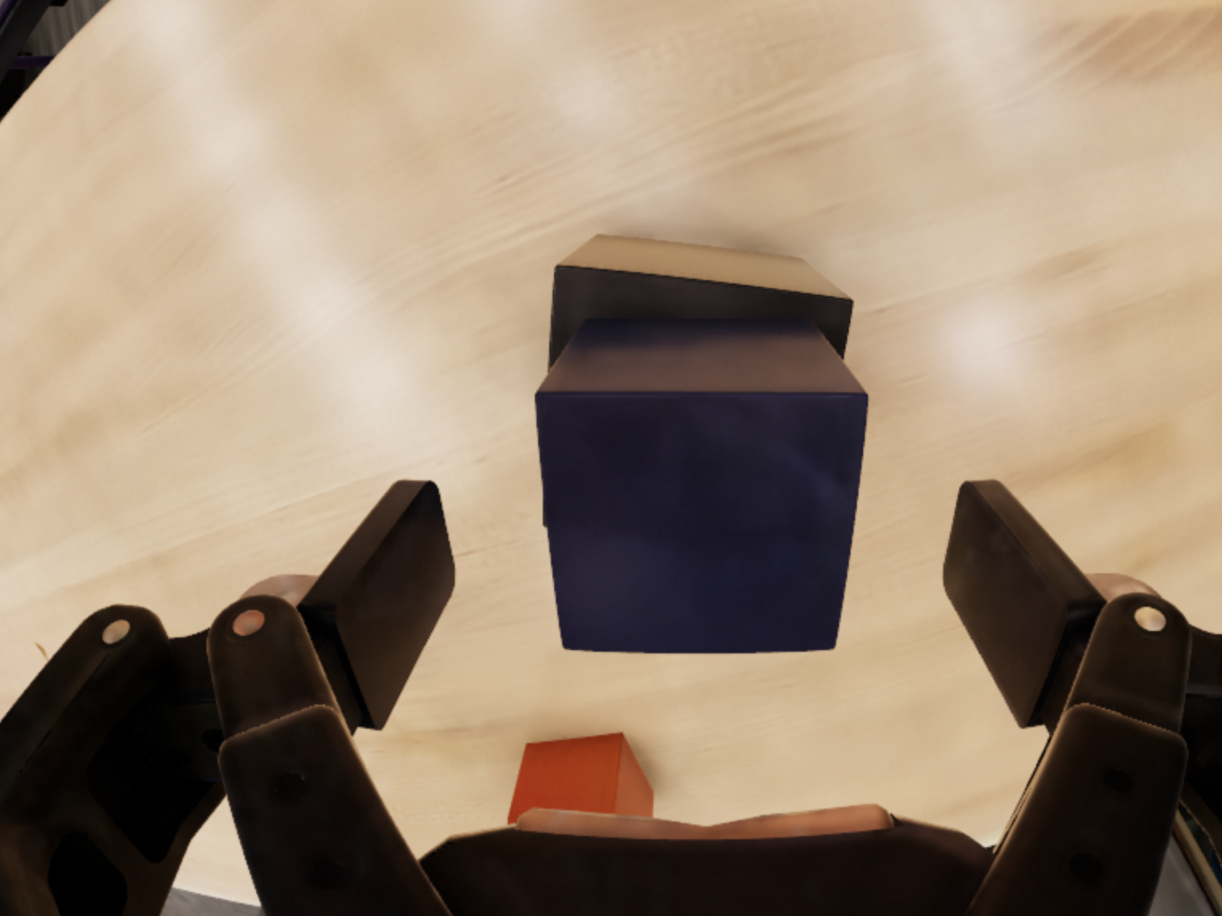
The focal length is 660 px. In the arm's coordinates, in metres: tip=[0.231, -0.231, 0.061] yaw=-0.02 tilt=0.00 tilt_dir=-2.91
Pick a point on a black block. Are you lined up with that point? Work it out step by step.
Black block: pixel (586, 271)
Spot straight below the gripper: (697, 423)
Offset right in the image ≈ -0.024 m
Offset up in the image ≈ 0.036 m
Image right, in the arm's axes = (cos(yaw), sin(yaw)) = (cos(-0.02), sin(-0.02)) = (1.000, -0.020)
Image up, in the arm's axes = (-sin(yaw), cos(yaw)) = (0.020, 1.000)
Move = offset right × image right + offset up × image up = -0.024 × (1.000, -0.020) + 0.036 × (0.020, 1.000) = (-0.023, 0.036) m
Goal = tip + move = (0.231, -0.231) + (-0.023, 0.036) = (0.208, -0.195) m
Length of the move = √((-0.023)² + 0.036²) = 0.043 m
Lined up (within 0.02 m)? 0.043 ≥ 0.02, so no
